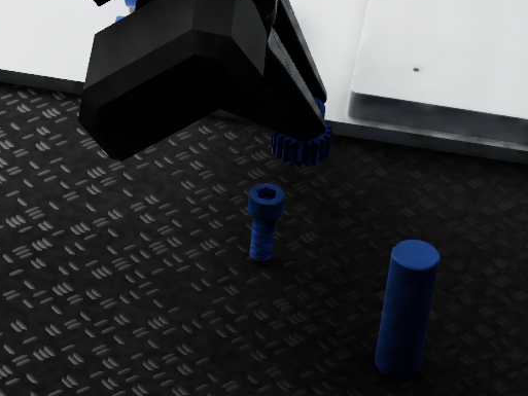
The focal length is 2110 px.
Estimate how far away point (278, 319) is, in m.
0.749
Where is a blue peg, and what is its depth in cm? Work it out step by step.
Location: (417, 262)
Edges: (384, 305), (430, 312)
Apparent size = √((430 − 384)² + (312 − 305)²) = 47 px
Actual size ≈ 1.6 cm
Depth = focal length × actual size / apparent size = 2110 × 1.6 / 47 = 71.8 cm
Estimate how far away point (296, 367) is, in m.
0.729
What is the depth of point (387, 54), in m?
0.853
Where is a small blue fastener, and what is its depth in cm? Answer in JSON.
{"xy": [258, 206], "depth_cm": 75.5}
